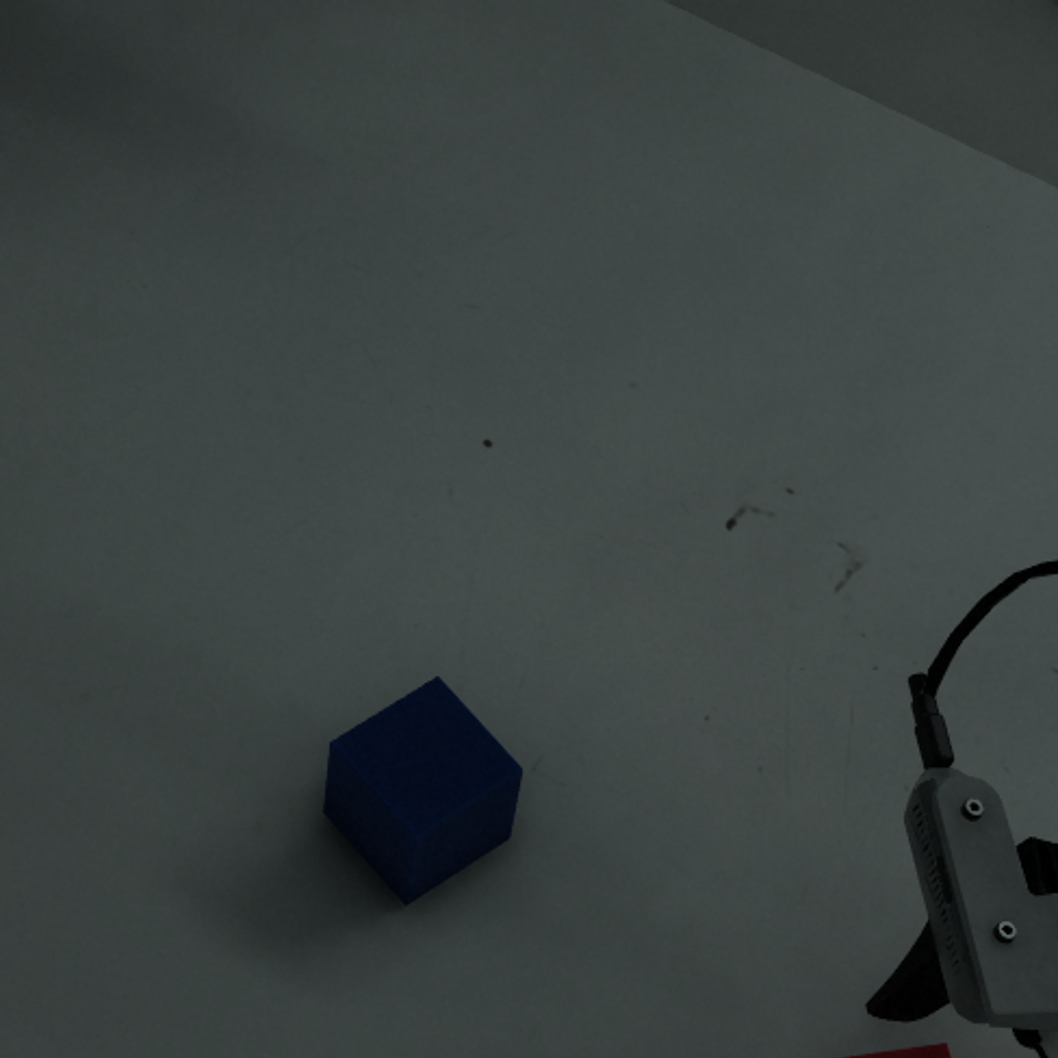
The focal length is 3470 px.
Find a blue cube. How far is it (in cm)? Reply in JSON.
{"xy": [397, 779], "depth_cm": 125.0}
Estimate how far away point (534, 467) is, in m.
1.394
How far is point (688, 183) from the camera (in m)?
1.486
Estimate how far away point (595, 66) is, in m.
1.509
